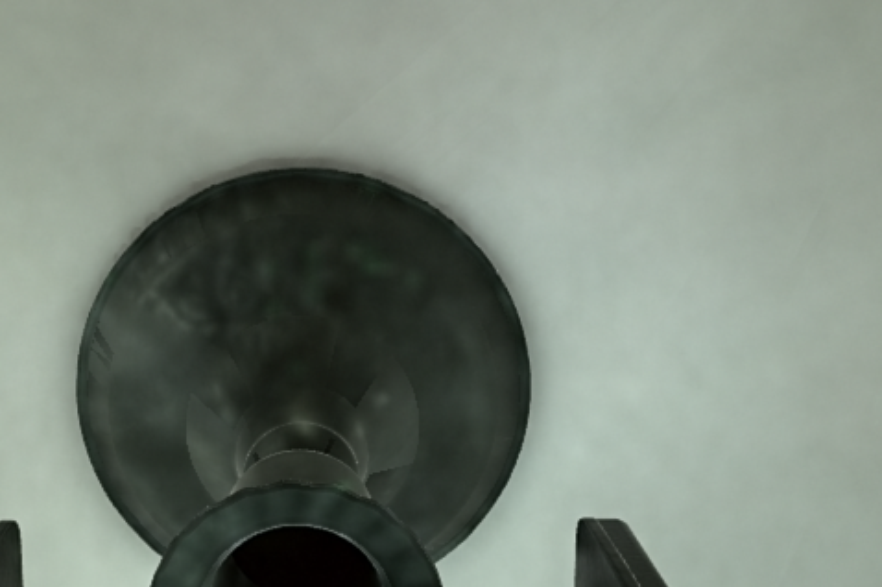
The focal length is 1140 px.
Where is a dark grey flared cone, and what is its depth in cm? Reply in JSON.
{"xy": [349, 460], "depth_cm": 19.5}
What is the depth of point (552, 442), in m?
0.243
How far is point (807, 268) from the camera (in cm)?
23.7
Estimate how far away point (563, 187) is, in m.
0.235
